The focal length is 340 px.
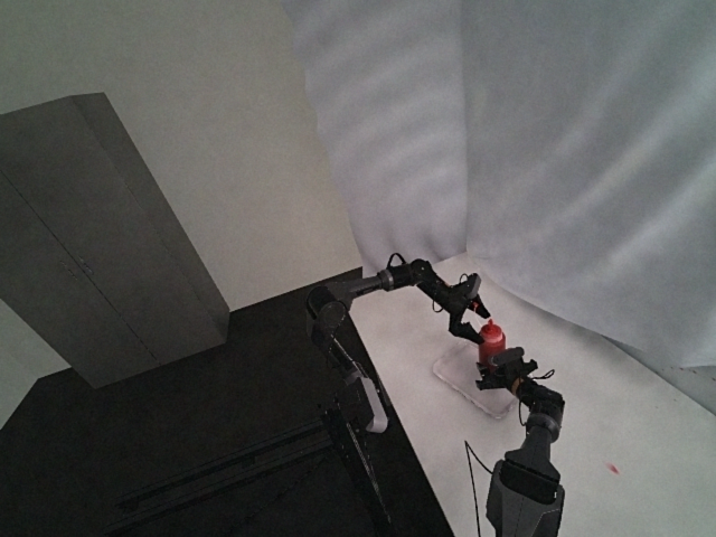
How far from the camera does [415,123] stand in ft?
4.773

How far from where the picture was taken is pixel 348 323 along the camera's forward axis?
2.513 meters

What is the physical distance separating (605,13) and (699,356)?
739 mm

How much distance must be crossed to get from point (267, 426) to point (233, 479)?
106.5 centimetres

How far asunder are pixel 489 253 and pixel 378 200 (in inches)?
25.84

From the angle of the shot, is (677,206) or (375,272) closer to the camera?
(677,206)

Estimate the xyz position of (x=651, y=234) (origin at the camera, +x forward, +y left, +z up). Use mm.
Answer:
(717, -625, 73)

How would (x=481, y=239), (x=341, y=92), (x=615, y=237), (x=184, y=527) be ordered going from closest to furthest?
(x=615, y=237), (x=184, y=527), (x=481, y=239), (x=341, y=92)

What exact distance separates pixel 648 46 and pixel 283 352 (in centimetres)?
232.6

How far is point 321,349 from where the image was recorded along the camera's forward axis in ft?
2.651

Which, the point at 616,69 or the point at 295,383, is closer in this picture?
the point at 616,69

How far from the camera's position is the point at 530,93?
0.956 m

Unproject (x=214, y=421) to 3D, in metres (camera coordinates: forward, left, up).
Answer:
(2.066, 0.883, -0.937)

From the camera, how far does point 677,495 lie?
70.7 centimetres

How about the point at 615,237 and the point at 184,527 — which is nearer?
the point at 615,237

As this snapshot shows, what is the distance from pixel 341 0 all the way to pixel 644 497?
1769 mm

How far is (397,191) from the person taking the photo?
170.2 centimetres

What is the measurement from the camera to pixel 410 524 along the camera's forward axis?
1242 millimetres

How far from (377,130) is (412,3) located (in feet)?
1.542

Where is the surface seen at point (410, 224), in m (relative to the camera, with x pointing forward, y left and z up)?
(1.779, -0.275, 0.234)

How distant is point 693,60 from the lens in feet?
1.854

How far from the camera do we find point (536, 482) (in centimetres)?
50.3

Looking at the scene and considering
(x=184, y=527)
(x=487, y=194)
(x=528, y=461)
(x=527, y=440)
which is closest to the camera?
(x=528, y=461)
